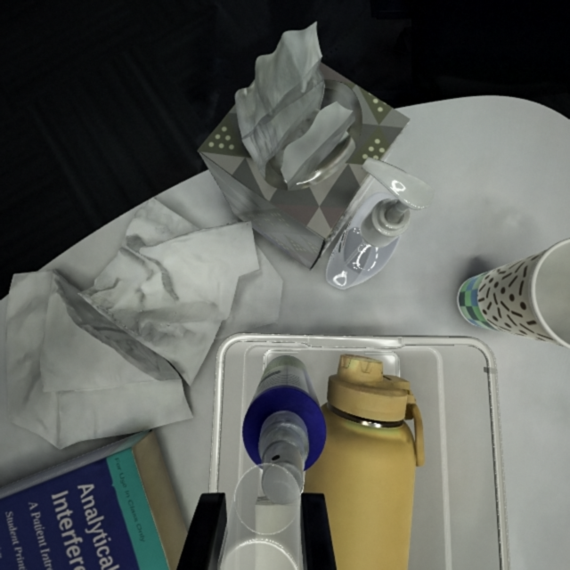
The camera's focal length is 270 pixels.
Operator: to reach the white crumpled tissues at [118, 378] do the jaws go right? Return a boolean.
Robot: False
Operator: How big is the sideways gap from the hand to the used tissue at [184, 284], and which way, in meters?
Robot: Left 0.103 m
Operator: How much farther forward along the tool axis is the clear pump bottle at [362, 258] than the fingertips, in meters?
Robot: 0.145 m
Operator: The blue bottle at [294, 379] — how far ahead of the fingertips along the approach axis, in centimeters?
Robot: 10.8 cm
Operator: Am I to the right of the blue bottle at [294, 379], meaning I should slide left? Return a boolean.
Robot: False
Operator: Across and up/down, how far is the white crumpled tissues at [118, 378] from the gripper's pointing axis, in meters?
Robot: Left 0.158 m, then down 0.062 m
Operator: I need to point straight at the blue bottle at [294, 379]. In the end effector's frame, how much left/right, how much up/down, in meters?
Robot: Right 0.013 m, then down 0.020 m
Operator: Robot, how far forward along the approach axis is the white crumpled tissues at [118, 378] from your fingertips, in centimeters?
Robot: 17.9 cm
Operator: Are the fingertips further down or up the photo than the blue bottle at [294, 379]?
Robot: Down
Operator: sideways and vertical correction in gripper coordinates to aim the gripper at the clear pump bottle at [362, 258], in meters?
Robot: Right 0.066 m, then up 0.061 m
